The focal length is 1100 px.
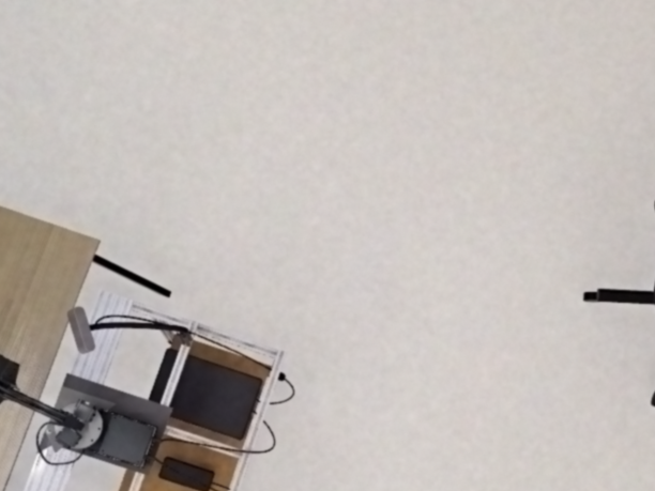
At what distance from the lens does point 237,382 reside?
2728mm

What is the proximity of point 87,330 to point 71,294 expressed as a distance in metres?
0.375

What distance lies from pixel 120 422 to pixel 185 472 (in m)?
0.606

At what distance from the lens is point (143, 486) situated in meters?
2.958

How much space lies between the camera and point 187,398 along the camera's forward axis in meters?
2.712

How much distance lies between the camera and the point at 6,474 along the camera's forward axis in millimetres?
2409

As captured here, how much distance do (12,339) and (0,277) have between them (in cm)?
14.1

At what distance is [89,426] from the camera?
92.06 inches

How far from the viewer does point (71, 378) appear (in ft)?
8.042

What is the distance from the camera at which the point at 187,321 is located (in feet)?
8.264

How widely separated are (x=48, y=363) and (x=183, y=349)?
295mm

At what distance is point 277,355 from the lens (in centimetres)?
250.1

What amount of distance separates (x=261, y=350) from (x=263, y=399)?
117 millimetres

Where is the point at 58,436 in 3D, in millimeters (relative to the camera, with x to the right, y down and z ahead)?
(-554, 395, 2285)

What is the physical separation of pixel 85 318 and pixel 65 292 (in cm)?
37.0

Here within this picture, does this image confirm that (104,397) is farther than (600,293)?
No

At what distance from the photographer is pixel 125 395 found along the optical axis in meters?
2.454

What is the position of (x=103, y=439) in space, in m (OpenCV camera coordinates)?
(-0.480, 0.415, 2.368)

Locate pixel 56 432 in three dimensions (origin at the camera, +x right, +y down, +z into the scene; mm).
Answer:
(-570, 394, 2331)
